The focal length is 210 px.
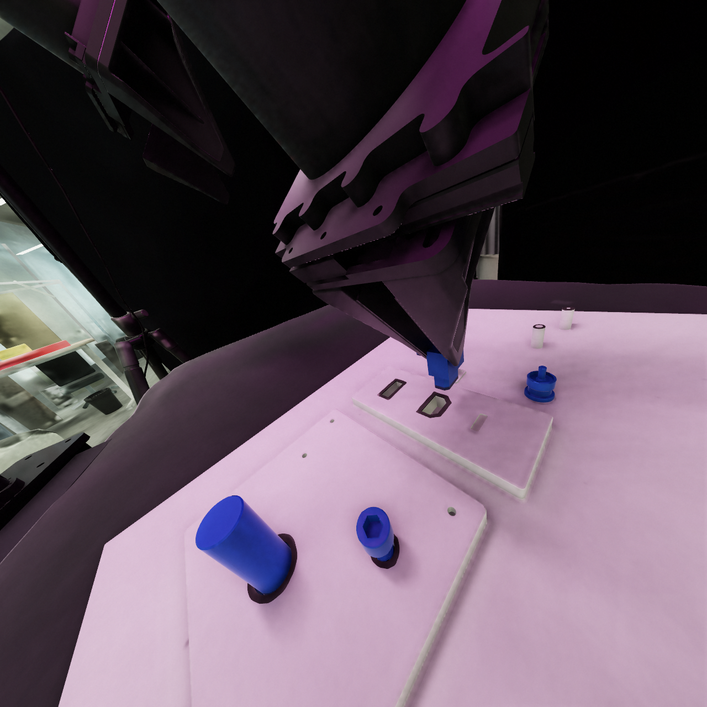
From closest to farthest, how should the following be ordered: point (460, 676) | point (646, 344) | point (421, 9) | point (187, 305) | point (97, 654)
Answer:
point (421, 9) → point (460, 676) → point (97, 654) → point (646, 344) → point (187, 305)

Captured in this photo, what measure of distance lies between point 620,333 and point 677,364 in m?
0.042

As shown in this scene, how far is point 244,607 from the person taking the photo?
82 millimetres

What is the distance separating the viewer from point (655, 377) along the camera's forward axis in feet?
0.406

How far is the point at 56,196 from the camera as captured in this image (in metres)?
0.830

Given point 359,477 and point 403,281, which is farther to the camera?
point 359,477

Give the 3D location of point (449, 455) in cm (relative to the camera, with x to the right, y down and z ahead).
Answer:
(5.3, 5.6, 11.4)

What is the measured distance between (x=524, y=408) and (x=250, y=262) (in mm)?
1066

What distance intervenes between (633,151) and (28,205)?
1.071 metres

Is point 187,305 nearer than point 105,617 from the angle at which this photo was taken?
No

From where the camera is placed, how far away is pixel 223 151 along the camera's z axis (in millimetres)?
189

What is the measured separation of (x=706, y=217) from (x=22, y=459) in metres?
1.109

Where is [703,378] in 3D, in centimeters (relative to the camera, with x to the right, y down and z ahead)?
(19.3, 1.4, 11.6)

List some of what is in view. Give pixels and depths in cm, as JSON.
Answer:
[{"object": "blue socket-head screw", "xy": [378, 544], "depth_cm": 7.2}, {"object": "blue cylinder peg", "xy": [264, 569], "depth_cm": 7.8}]

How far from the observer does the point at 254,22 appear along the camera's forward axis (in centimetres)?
3.8

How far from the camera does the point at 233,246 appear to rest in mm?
899

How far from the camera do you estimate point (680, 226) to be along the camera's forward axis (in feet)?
1.311

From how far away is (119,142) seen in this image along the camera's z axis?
2.521 ft
